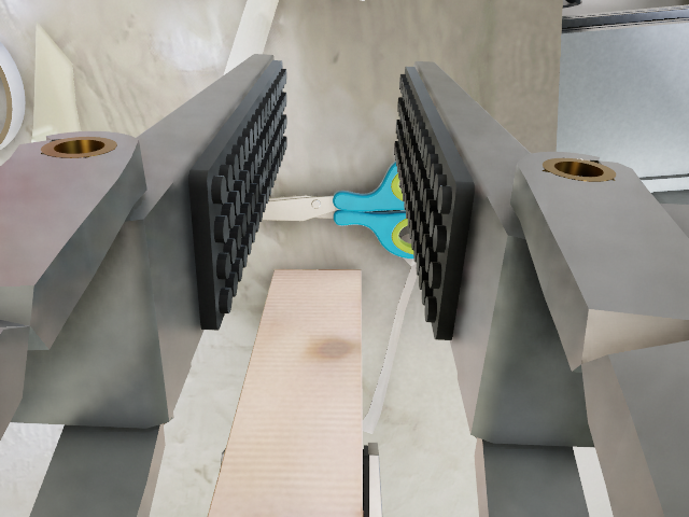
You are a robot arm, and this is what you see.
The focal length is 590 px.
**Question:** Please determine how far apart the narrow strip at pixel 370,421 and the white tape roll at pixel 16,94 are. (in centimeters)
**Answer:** 30.1 centimeters

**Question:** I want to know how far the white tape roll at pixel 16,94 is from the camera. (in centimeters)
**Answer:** 31.6 centimeters

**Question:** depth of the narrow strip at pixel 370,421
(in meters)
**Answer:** 0.423 meters

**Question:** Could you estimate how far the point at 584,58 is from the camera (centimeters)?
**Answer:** 71.6 centimeters

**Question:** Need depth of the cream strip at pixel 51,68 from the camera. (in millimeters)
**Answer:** 316 millimeters

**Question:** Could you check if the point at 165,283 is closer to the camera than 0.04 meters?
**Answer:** no

